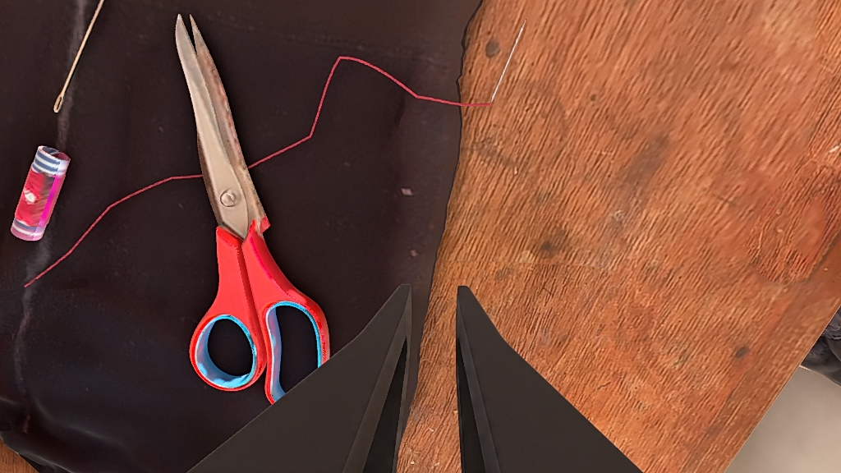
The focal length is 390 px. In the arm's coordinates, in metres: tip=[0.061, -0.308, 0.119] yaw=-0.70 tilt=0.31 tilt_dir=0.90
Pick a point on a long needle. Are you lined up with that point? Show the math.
Long needle: at (99, 9)
Where the gripper would land: (439, 228)
Gap right in the image ≈ -0.155 m
Gap up in the image ≈ 0.100 m
Image right, in the arm's axes = (cos(yaw), sin(yaw)) = (cos(-0.70), sin(-0.70)) = (0.765, -0.644)
Image up, in the arm's axes = (-sin(yaw), cos(yaw)) = (0.644, 0.765)
Move = gap right × image right + gap up × image up = -0.155 × (0.765, -0.644) + 0.100 × (0.644, 0.765) = (-0.054, 0.176) m
New position = tip + move = (0.061, -0.308) + (-0.054, 0.176) = (0.007, -0.132) m
Length of the move = √((-0.054)² + 0.176²) = 0.184 m
Lined up (within 0.02 m)? 0.184 ≥ 0.02, so no
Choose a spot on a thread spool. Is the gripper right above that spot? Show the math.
Thread spool: at (48, 166)
Where the gripper would land: (439, 228)
Gap right in the image ≈ -0.189 m
Gap up in the image ≈ 0.030 m
Image right, in the arm's axes = (cos(yaw), sin(yaw)) = (cos(-0.70), sin(-0.70)) = (0.765, -0.644)
Image up, in the arm's axes = (-sin(yaw), cos(yaw)) = (0.644, 0.765)
Move = gap right × image right + gap up × image up = -0.189 × (0.765, -0.644) + 0.030 × (0.644, 0.765) = (-0.125, 0.145) m
New position = tip + move = (0.061, -0.308) + (-0.125, 0.145) = (-0.064, -0.163) m
Length of the move = √((-0.125)² + 0.145²) = 0.191 m
Lined up (within 0.02 m)? 0.191 ≥ 0.02, so no
